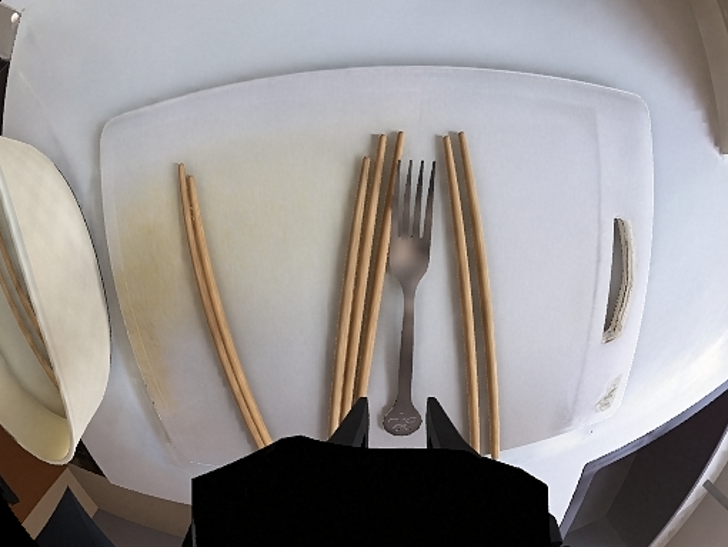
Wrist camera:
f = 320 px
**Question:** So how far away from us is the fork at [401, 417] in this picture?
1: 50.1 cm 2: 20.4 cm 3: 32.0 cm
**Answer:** 2

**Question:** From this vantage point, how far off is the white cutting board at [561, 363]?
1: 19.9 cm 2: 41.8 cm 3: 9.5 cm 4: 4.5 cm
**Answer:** 1

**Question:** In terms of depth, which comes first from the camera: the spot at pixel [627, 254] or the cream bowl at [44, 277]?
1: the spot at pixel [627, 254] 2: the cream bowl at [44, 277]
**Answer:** 2

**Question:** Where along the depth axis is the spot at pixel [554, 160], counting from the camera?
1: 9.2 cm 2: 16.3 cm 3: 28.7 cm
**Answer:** 2

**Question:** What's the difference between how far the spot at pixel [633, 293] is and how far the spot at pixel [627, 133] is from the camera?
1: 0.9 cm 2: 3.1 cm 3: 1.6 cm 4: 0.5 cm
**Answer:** 2

